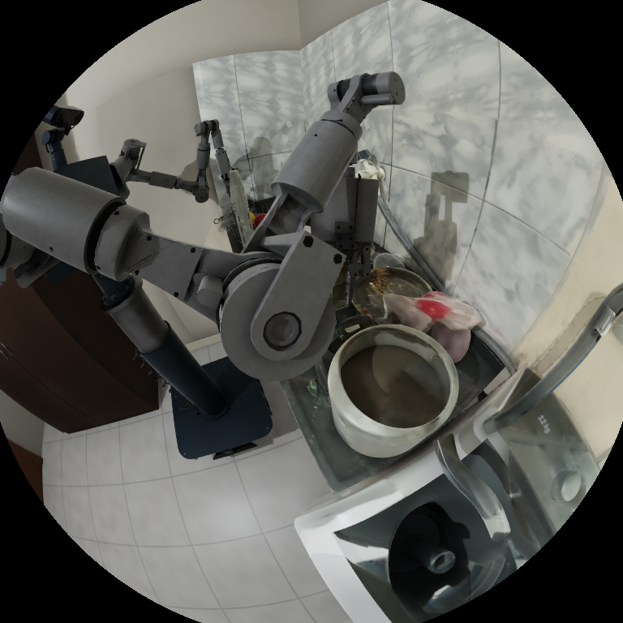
How far apart are the grey hose near (439, 289) and the surface at (354, 502) in real space, point to point? [m] Return JSON.

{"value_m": 0.547}

Could you estimate how far the grey hose near (439, 289) is from the camera? [m] Return JSON.

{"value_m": 0.559}

Which of the surface at (242, 378) or the surface at (400, 326) is the shorter distance from the camera? Return JSON.

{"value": "surface at (400, 326)"}

How far off is the surface at (354, 502) from whoever took this picture? [m] Return JSON.

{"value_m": 0.278}

